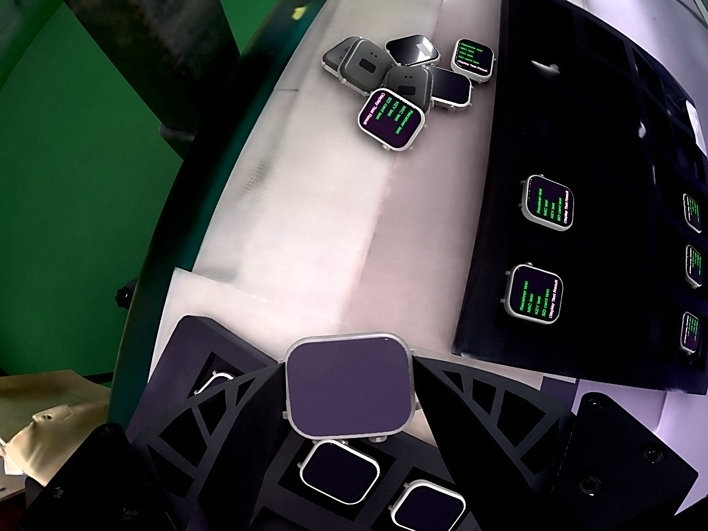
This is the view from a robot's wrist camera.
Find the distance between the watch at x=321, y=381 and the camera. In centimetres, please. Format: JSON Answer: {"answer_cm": 11.2}
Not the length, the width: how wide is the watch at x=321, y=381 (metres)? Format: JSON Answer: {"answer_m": 0.043}
